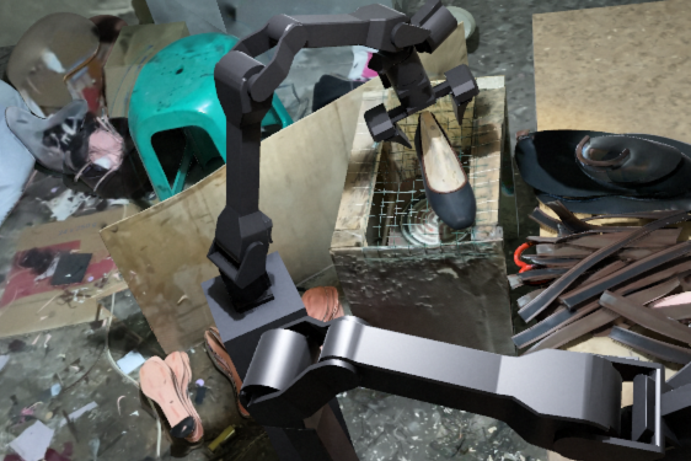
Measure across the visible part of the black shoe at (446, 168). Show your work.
True span ~ 7.1 cm
Edge pixels: (422, 179), (460, 162)
Apparent span = sqrt((460 - 422)**2 + (179 - 162)**2) = 42 px
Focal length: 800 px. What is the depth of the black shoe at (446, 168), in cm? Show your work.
Distance from the camera = focal length * true span / apparent span = 800 * 7.1 / 42 = 135.2 cm
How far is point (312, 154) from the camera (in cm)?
169.2
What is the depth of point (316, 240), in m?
1.885
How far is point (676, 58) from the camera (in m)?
1.454
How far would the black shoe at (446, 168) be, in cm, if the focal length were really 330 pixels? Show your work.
Distance from the camera = focal length * true span / apparent span = 330 * 7.1 / 42 = 55.8 cm
